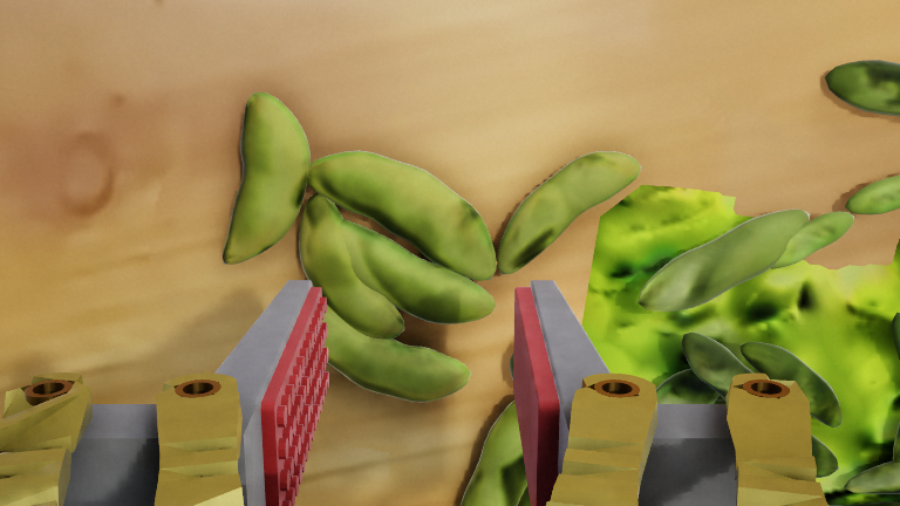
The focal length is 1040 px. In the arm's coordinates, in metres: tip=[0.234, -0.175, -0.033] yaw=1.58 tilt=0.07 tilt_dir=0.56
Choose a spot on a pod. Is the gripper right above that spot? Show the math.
Pod: at (879, 476)
Spot straight below the gripper: (418, 250)
Error right in the picture ~ 0.108 m
Error up in the picture ~ -0.046 m
Picture right, in the arm's axes = (cos(yaw), sin(yaw)) = (cos(1.58), sin(1.58)) = (-0.009, 1.000)
Picture up, in the arm's axes = (-sin(yaw), cos(yaw)) = (-1.000, -0.009)
Move = error right * picture right + error up * picture up = 0.108 * (-0.009, 1.000) + (-0.046) * (-1.000, -0.009) = (0.045, 0.108) m
Target = tip + move = (0.234, -0.175) + (0.045, 0.108) = (0.279, -0.067) m
Length of the move = sqrt(0.045**2 + 0.108**2) = 0.117 m
Lined up (within 0.02 m)? 0.117 >= 0.02, so no
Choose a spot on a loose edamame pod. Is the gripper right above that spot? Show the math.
Loose edamame pod: at (580, 191)
Spot straight below the gripper: (418, 250)
Error right in the picture ~ 0.037 m
Error up in the picture ~ 0.018 m
Picture right, in the arm's axes = (cos(yaw), sin(yaw)) = (cos(1.58), sin(1.58)) = (-0.009, 1.000)
Picture up, in the arm's axes = (-sin(yaw), cos(yaw)) = (-1.000, -0.009)
Move = error right * picture right + error up * picture up = 0.037 * (-0.009, 1.000) + 0.018 * (-1.000, -0.009) = (-0.018, 0.037) m
Target = tip + move = (0.234, -0.175) + (-0.018, 0.037) = (0.216, -0.138) m
Length of the move = sqrt((-0.018)**2 + 0.037**2) = 0.041 m
Lined up (within 0.02 m)? 0.041 >= 0.02, so no
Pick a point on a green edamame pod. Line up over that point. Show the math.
Green edamame pod: at (270, 182)
Spot straight below the gripper: (418, 250)
Error right in the picture ~ -0.034 m
Error up in the picture ~ 0.019 m
Picture right, in the arm's axes = (cos(yaw), sin(yaw)) = (cos(1.58), sin(1.58)) = (-0.009, 1.000)
Picture up, in the arm's axes = (-sin(yaw), cos(yaw)) = (-1.000, -0.009)
Move = error right * picture right + error up * picture up = -0.034 * (-0.009, 1.000) + 0.019 * (-1.000, -0.009) = (-0.019, -0.034) m
Target = tip + move = (0.234, -0.175) + (-0.019, -0.034) = (0.215, -0.209) m
Length of the move = sqrt((-0.019)**2 + (-0.034)**2) = 0.039 m
Lined up before the move (within 0.02 m)? 0.039 >= 0.02, so no
